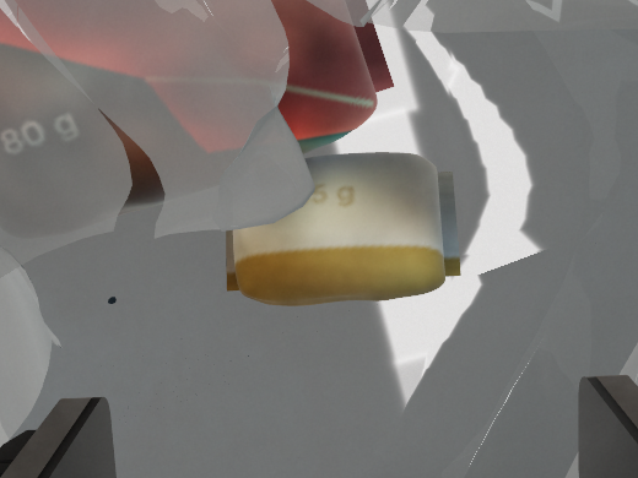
Along the camera's viewing axis, the spot at (293,282) is 22.3 centimeters out.
From the camera's viewpoint, the farther of the spot at (329,246) and the spot at (107,440) is the spot at (329,246).
As far as I can tell, the spot at (355,179) is 21.5 centimeters from the camera.
The range from the camera to the spot at (319,124) is 21.3 centimeters.
The camera sees the spot at (351,189) at a depth of 21.4 centimeters.
Relative to the camera, the spot at (318,76) sits at a depth of 20.6 centimeters.
